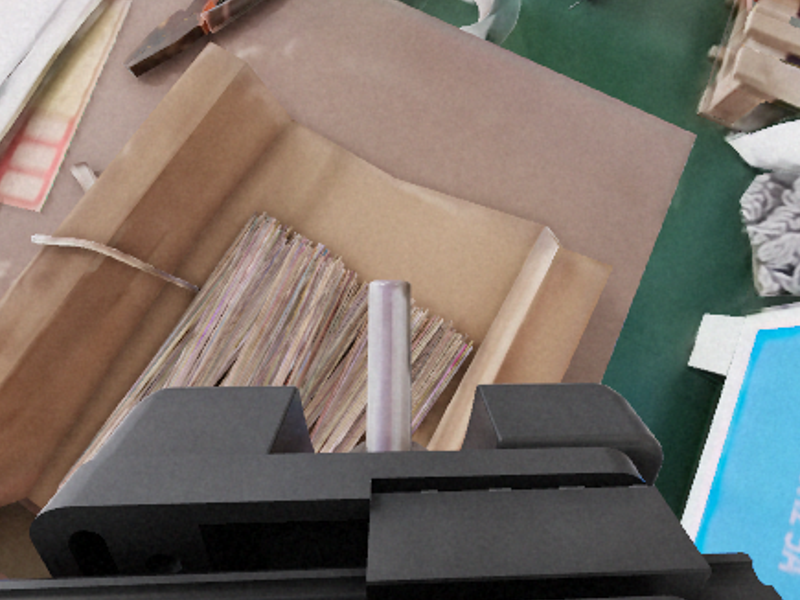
Input: How far forward along the approach axis does the pliers seen at [181, 30] sit relative to the gripper's fingertips, in cm? Answer in JSON.
Output: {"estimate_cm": 25.5}
Input: What's the vertical misalignment between the gripper heading and the pliers seen at [181, 30], seen in the wrist cam, in cm? Answer in JSON. Count down as positive.
Output: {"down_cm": -17.8}
Input: With respect to the gripper, is the pliers seen at [181, 30] located on the left or on the right? Answer in JSON.
Output: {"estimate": "left"}
